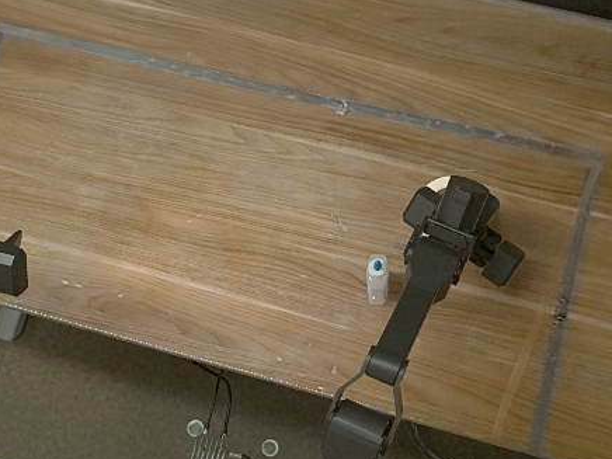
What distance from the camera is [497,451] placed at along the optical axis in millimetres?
2256

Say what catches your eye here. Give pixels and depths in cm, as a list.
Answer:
- glue bottle (379,285): 140.3 cm

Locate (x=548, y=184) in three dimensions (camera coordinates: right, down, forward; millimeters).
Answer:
(388, -72, 1540)

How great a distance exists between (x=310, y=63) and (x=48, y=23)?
1.524ft

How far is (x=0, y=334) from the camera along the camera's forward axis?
239.8 centimetres

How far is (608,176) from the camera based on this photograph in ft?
5.044

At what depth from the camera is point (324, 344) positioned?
58.36 inches

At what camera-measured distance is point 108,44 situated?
167.6 centimetres

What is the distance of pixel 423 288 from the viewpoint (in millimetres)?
1225

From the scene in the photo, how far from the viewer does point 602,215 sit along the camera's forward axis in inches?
59.73

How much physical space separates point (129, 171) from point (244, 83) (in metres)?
0.243

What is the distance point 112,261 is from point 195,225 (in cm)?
14.4

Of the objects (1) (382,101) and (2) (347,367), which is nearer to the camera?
(2) (347,367)

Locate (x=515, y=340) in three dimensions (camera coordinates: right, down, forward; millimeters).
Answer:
(321, 170, 1464)

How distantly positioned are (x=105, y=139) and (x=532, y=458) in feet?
4.172

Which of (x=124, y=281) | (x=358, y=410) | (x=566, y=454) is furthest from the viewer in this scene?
(x=124, y=281)

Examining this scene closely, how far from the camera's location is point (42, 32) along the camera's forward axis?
1.692 m

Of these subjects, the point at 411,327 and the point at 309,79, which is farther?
the point at 309,79
